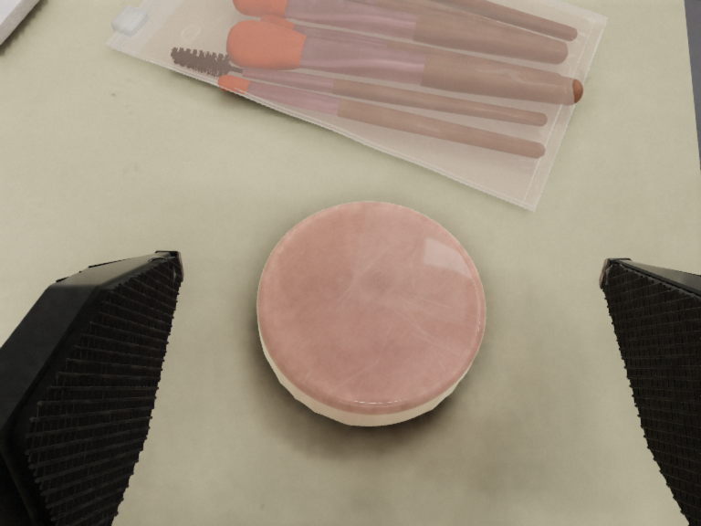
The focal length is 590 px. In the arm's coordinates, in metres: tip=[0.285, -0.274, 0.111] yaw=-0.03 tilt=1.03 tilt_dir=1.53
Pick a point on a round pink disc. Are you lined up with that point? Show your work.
Round pink disc: pixel (397, 309)
Where the gripper would land if lowered vertically: (378, 331)
Gap right in the picture ≈ 0.005 m
Gap up in the picture ≈ 0.006 m
Picture right, in the arm's axes = (cos(yaw), sin(yaw)) = (cos(-0.03), sin(-0.03)) = (1.000, -0.030)
Picture up, in the arm's axes = (-sin(yaw), cos(yaw)) = (0.030, 1.000)
Move = gap right × picture right + gap up × picture up = 0.005 × (1.000, -0.030) + 0.006 × (0.030, 1.000) = (0.005, 0.006) m
Target = tip + move = (0.285, -0.274) + (0.005, 0.006) = (0.290, -0.268) m
Length of the move = √(0.005² + 0.006²) = 0.008 m
Lined up (within 0.02 m)? 0.008 < 0.02, so yes
